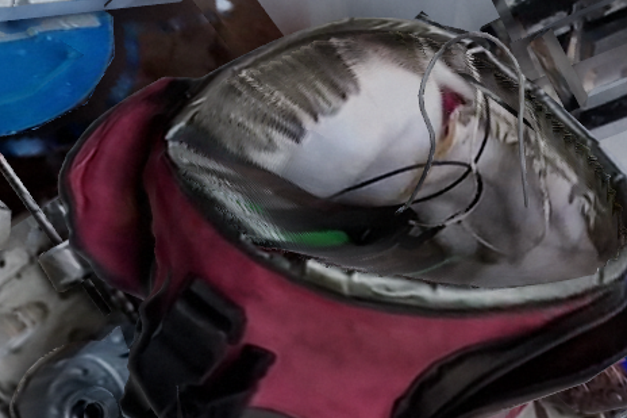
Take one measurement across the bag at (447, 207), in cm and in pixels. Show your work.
Physical size ≈ 28.2 cm
Edges: (140, 304), (616, 155)
Size in the image = √((616 − 140)² + (304 − 155)²) = 499 px
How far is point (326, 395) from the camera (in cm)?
44.1
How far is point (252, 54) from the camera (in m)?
0.49
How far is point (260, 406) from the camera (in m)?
0.43
